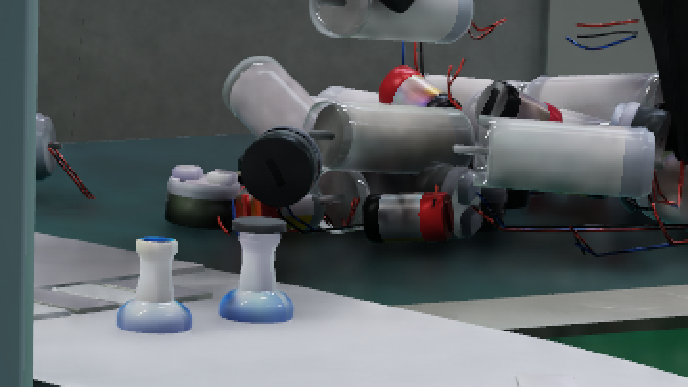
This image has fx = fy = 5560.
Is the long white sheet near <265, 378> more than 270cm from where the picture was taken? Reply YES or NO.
NO.
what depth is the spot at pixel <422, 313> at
The spot at pixel <422, 313> sits about 152cm away.
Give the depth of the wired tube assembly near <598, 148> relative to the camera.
Roughly 160cm.
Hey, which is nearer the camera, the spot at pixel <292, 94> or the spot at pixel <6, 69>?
The spot at pixel <6, 69>.
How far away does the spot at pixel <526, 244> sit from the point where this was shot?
I'd say 165cm.
